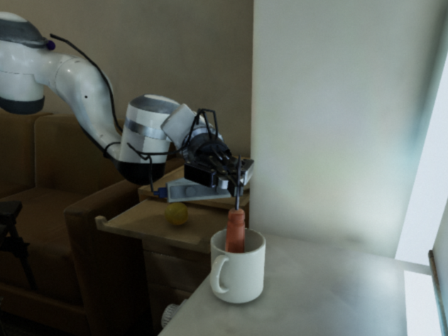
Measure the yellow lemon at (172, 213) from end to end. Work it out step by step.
True size: about 6.7 cm
Endpoints: (164, 213), (188, 213)
Apparent size = 188 - 164 = 24 px
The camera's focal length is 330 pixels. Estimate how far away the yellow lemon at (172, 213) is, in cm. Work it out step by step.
Distance = focal length * true size / apparent size = 330 * 6.7 / 24 = 92.1 cm
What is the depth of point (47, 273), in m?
1.26
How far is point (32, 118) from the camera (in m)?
1.75
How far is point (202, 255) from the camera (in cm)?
114.3
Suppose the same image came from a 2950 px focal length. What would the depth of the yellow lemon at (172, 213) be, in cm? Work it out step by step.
Distance = focal length * true size / apparent size = 2950 * 6.7 / 24 = 823.5 cm
